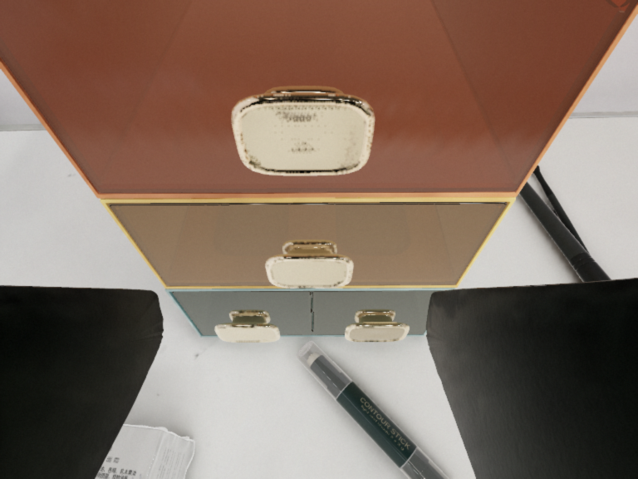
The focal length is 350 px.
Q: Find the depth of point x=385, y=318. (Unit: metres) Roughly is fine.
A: Roughly 0.22 m from the viewpoint.
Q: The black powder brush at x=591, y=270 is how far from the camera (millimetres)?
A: It's 271 mm away.
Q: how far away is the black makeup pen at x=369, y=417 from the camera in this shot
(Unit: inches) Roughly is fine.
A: Looks like 8 in.
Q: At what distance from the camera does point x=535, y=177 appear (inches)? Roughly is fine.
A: Looks like 14 in.
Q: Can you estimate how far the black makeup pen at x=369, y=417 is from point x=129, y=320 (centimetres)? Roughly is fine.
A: Around 18 cm.
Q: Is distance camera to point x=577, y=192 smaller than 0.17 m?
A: no
